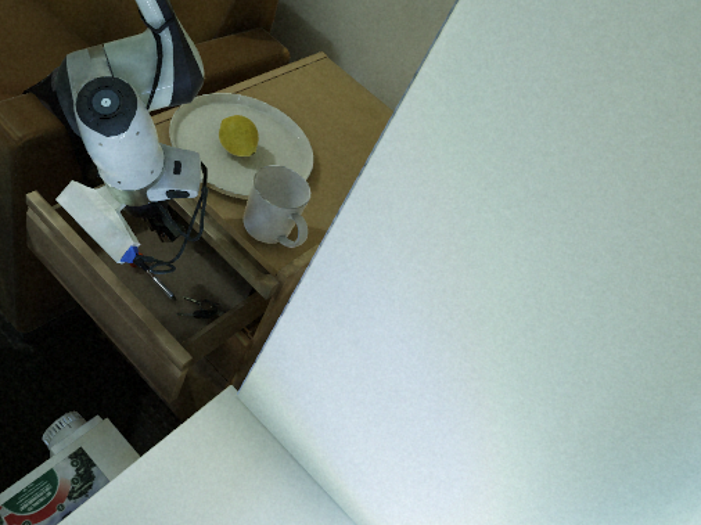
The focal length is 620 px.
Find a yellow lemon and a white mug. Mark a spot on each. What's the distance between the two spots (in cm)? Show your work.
Yellow lemon: at (245, 135), depth ≈ 106.5 cm
White mug: at (281, 190), depth ≈ 101.9 cm
Gap in the image plane ≈ 11.8 cm
Depth gap = 106.5 - 101.9 = 4.6 cm
Total distance = √(gap in the image plane² + depth gap²) = √(11.8² + 4.6²) = 12.7 cm
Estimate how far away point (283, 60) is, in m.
1.467
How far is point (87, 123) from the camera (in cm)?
70.1
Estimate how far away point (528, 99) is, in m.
0.378
